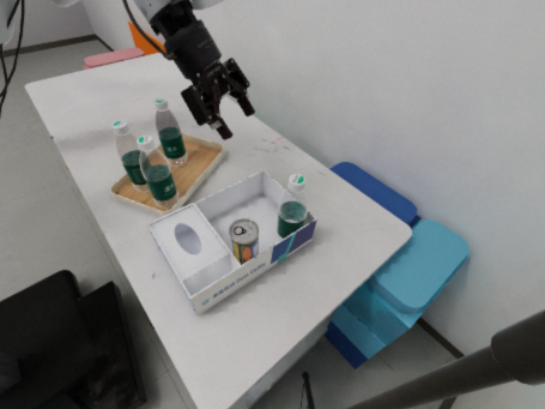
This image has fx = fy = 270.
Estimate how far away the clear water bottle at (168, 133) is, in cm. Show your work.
True span ≈ 16.0 cm
Endpoints: (163, 110), (177, 166)
Span in the image = √((177 - 163)² + (166 - 110)²) = 58 px
Depth = focal length · true span / span in the image = 270 · 16.0 / 58 = 74.5 cm
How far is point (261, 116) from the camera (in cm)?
121.0
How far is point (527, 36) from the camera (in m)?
0.473
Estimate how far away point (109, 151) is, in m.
0.838
